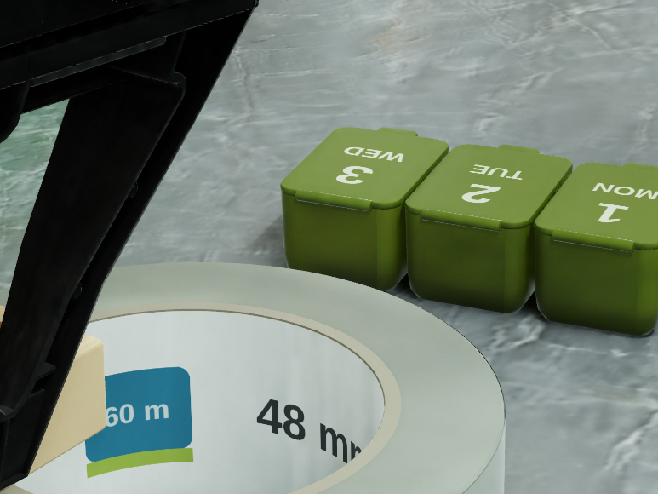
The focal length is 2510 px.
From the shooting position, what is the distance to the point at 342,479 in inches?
16.36

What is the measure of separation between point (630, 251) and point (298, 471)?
0.102m

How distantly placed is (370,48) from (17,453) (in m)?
0.368

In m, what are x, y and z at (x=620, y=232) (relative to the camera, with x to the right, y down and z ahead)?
(0.063, -0.003, 0.545)

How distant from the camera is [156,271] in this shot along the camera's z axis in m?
0.487

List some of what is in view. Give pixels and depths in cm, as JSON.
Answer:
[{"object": "green box", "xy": [555, 232], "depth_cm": 54.6}]

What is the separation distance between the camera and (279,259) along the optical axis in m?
0.588

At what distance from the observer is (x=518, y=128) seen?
65.9 cm

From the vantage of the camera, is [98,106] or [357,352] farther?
[357,352]

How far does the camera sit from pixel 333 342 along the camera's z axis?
1.513 feet

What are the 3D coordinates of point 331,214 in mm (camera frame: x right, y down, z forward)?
(1, -7, 567)

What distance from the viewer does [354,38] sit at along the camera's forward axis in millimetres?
719

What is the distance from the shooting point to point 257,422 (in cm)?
48.0

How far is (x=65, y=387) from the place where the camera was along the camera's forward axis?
1.215 ft

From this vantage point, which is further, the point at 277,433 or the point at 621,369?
the point at 621,369

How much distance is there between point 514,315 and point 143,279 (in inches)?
4.33

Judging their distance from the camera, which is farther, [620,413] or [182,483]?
[620,413]

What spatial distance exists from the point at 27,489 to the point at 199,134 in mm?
202
